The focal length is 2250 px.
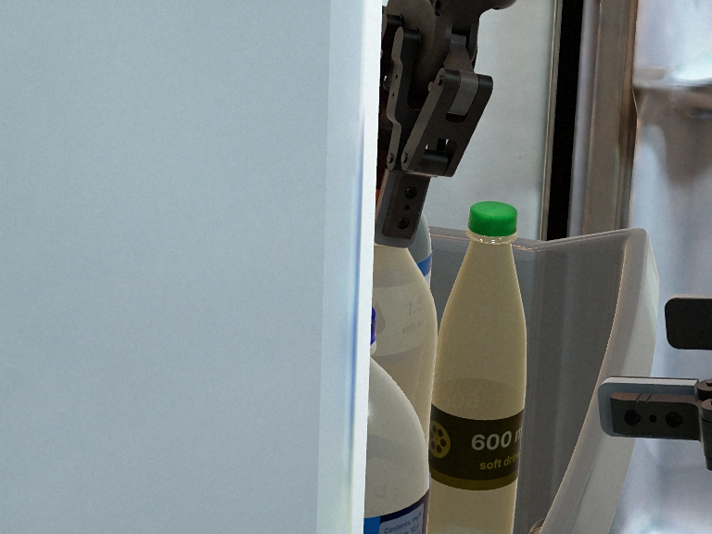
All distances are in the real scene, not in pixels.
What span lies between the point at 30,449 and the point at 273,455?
0.106 m

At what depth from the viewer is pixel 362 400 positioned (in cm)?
92.4

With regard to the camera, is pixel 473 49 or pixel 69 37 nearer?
pixel 69 37

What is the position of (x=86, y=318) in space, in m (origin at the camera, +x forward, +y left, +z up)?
(0.923, 0.110, -0.021)

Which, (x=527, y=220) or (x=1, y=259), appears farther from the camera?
(x=527, y=220)

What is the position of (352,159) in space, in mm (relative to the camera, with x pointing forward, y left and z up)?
(872, 1, 41)

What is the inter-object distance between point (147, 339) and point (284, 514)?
0.093 metres

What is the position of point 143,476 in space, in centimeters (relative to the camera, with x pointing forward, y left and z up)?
(94.4, 8.9, -8.8)

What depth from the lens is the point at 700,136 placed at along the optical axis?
1.453 meters

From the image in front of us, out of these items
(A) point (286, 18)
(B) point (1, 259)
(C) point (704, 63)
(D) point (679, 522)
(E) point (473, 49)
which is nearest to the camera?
(A) point (286, 18)

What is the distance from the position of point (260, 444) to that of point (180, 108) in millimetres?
145

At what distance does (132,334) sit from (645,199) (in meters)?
0.601

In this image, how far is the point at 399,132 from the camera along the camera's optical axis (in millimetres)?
1086

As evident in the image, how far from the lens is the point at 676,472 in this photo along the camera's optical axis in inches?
60.61

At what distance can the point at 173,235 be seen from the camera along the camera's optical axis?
0.901 m

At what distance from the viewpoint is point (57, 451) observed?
37.36 inches

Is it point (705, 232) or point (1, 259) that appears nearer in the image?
point (1, 259)

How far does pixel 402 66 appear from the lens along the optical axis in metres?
1.078

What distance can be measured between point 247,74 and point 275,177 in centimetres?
4.3

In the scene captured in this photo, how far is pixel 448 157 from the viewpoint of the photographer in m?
1.075

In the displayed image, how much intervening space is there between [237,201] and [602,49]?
588 mm

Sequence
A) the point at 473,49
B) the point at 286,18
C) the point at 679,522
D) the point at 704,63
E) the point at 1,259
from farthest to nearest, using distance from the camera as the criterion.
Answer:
the point at 679,522, the point at 704,63, the point at 473,49, the point at 1,259, the point at 286,18

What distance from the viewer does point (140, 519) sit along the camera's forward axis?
0.952 meters
